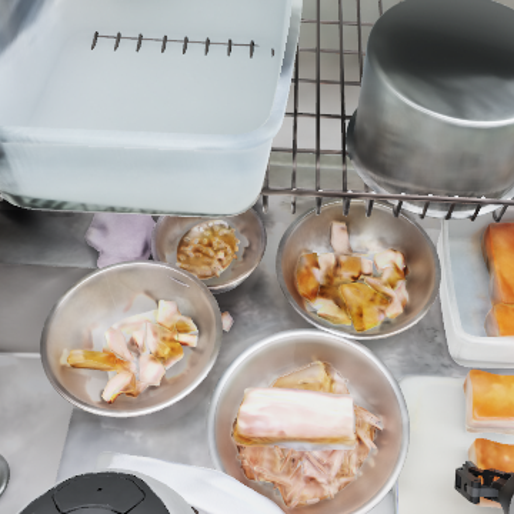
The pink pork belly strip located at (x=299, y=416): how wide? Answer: 7.9 cm.
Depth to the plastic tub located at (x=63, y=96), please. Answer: 65.8 cm.
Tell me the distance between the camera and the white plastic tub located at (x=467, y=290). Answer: 107.8 cm.
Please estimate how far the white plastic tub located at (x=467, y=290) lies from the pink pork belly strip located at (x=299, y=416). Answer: 38.3 cm.
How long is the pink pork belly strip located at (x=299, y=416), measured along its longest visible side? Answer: 15.5 cm.
